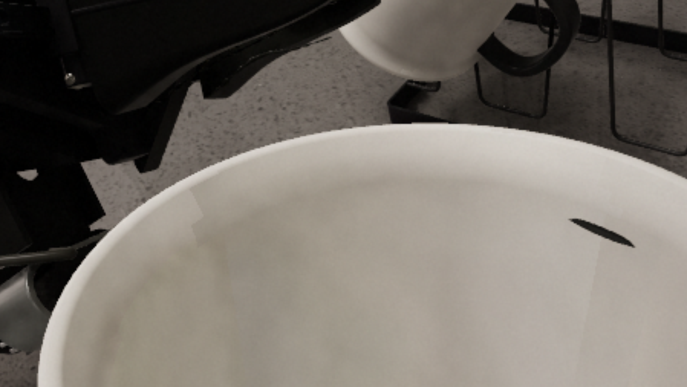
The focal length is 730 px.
Q1. depth from camera for point [204, 179]
[centimetres] Roughly is fine. Return JSON.
A1. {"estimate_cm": 12}

Q2. How far off is point [285, 242] from whoever took this picture? [centimetres] Roughly is fine. Return JSON.
A2. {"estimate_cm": 13}

Q3. I want to know how far point [204, 179] is from point [110, 195]. [centimetres] Roughly is fine. Return JSON.
A3. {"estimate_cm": 37}

Q4. How far is point [254, 260] from where the picture was taken? [centimetres] Roughly is fine. Return JSON.
A4. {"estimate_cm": 13}

Q5. From the camera's point of view, which is nearer: point [393, 341] or point [110, 195]? Return JSON.
A5. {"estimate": "point [393, 341]"}

Q6. Which has more distance from the camera: point [383, 384] or point [378, 190]? Return JSON.
A6. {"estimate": "point [383, 384]"}

Q7. How far does point [383, 384] sit from point [393, 341]? [centimetres] Roughly is fine. Return JSON.
A7. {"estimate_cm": 1}

